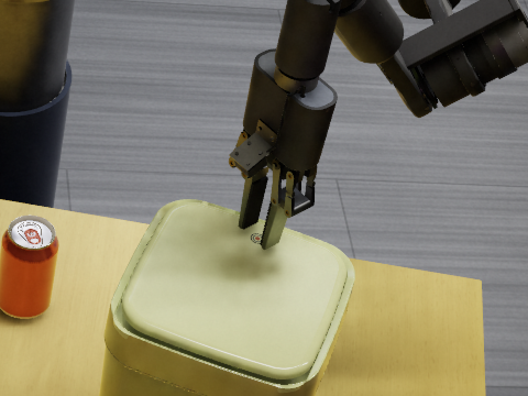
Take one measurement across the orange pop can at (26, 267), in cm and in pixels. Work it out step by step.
Real span ≈ 12.0 cm
Edges: (19, 317), (34, 215)
Apparent span = √((34 − 19)² + (317 − 215)²) = 103 px
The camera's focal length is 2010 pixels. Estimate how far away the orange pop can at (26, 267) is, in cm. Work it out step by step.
Distance from the camera = focal length × real span ÷ apparent span = 2010 × 12.0 ÷ 103 = 234.2 cm
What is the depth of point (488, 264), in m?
3.600
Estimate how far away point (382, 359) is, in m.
2.343
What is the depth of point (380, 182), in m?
3.718
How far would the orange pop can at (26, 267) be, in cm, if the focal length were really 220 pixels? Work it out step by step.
Distance from the camera = focal length × real span ÷ apparent span = 220 × 12.0 ÷ 103 = 25.6 cm
